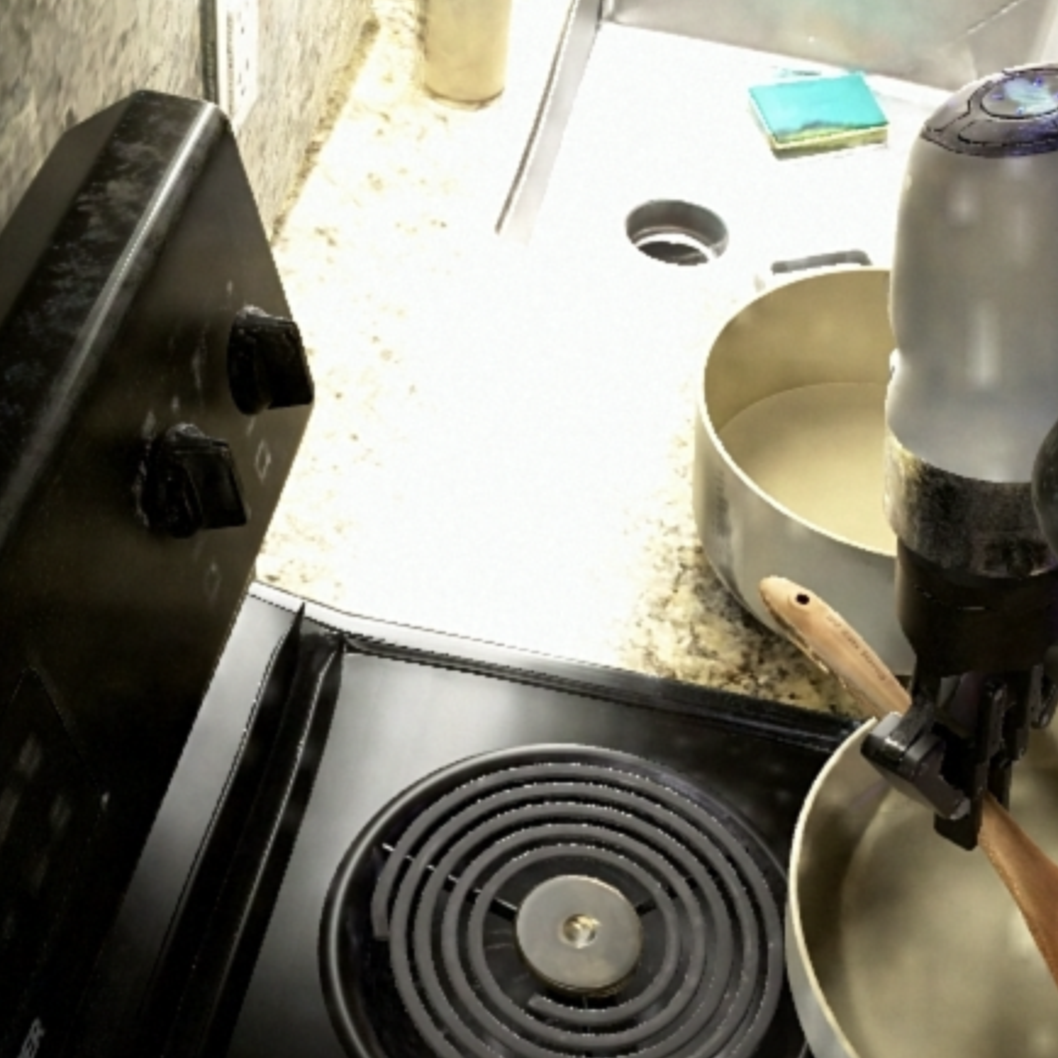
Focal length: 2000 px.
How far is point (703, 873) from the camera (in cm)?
92.9
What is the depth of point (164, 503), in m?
0.75
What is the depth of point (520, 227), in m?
1.44
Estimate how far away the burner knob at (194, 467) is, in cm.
78.5
